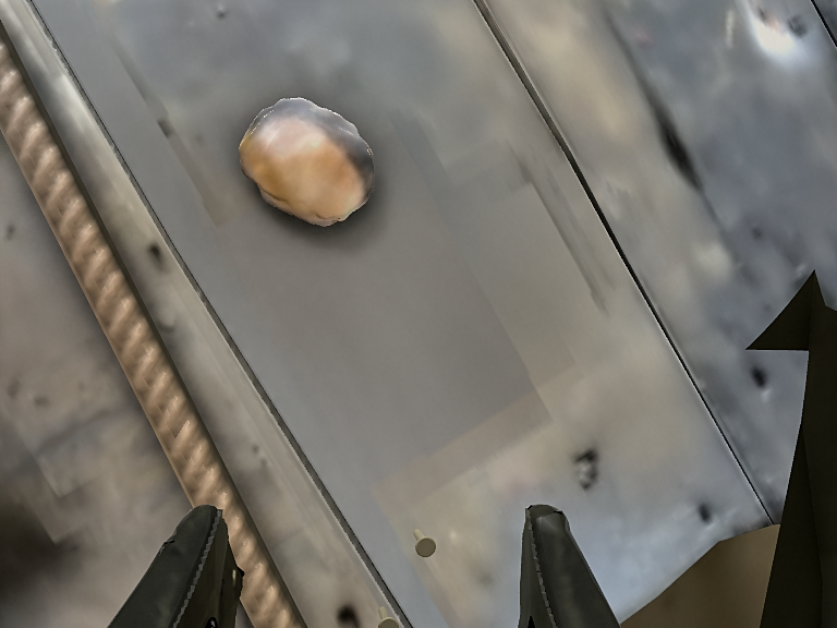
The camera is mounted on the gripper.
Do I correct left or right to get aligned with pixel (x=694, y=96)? Right
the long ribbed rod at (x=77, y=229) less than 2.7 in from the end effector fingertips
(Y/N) N
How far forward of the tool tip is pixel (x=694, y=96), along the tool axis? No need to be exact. 7 in
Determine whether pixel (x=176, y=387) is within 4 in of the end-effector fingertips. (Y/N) N
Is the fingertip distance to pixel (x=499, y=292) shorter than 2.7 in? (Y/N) N
